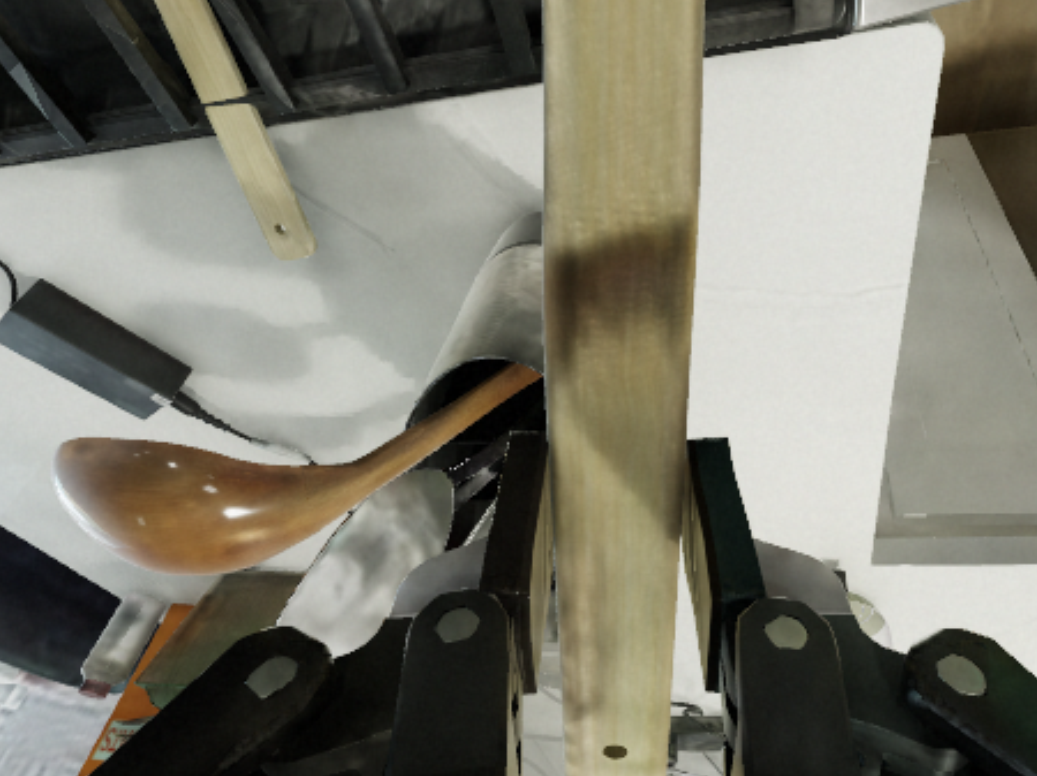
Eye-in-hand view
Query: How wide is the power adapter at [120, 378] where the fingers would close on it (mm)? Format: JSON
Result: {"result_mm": 54}
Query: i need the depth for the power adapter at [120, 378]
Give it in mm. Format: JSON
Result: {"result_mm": 482}
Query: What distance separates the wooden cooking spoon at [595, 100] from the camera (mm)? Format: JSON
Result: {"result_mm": 87}
